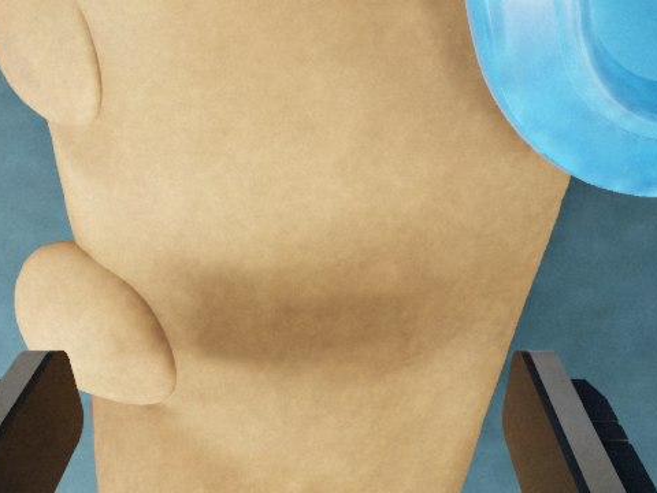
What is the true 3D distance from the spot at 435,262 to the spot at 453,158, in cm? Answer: 2.3 cm.
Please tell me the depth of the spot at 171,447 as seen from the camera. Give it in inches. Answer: 6.1 in.
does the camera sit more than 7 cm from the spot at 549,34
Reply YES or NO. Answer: YES.
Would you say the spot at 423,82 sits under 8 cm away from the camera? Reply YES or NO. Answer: NO.
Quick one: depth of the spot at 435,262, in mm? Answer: 131 mm.
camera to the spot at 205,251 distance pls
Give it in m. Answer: 0.131 m.
